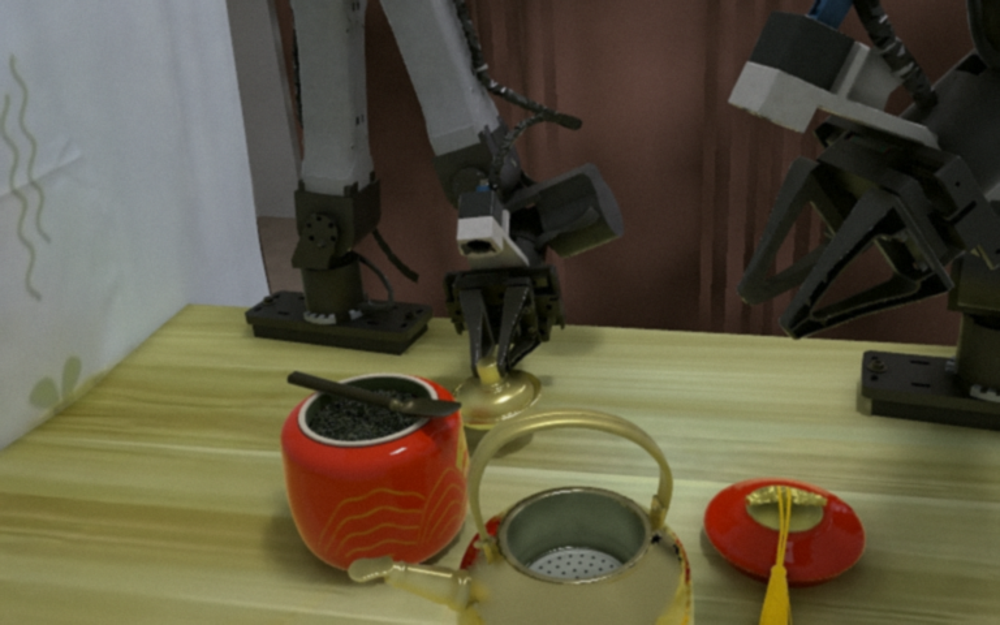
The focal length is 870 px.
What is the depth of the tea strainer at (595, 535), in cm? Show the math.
Physical size ≈ 7.8 cm
Opposite edges: (500, 535), (650, 535)
Size in the image = 650 - 500 = 150 px
Depth = focal length · physical size / size in the image = 870 · 7.8 / 150 = 45.2 cm
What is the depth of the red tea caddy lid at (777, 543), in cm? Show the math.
Physical size ≈ 8.9 cm
Opposite edges: (735, 569), (846, 503)
Size in the image = √((846 - 735)² + (569 - 503)²) = 129 px
Depth = focal length · physical size / size in the image = 870 · 8.9 / 129 = 60.0 cm
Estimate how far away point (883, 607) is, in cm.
52.7
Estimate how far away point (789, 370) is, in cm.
79.9
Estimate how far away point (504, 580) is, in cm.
43.3
